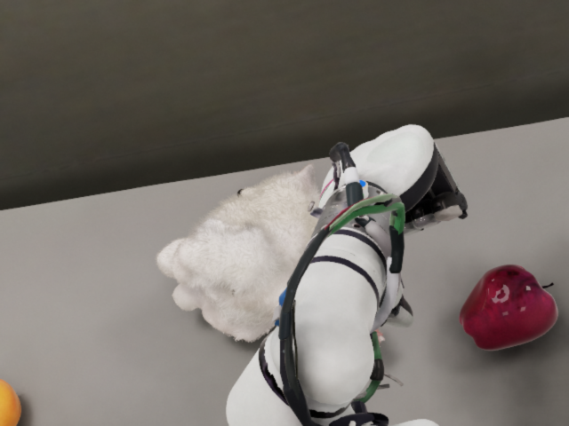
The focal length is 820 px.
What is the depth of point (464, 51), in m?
1.095
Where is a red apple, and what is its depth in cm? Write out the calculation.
Pixel: (500, 292)
Edges: (458, 318), (551, 295)
Size in the image = √((551 - 458)² + (318 - 295)²) = 96 px
True size ≈ 8.6 cm
Depth = focal length × true size / size in the image = 820 × 8.6 / 96 = 73.5 cm
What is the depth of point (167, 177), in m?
1.277
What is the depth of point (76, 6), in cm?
100.2
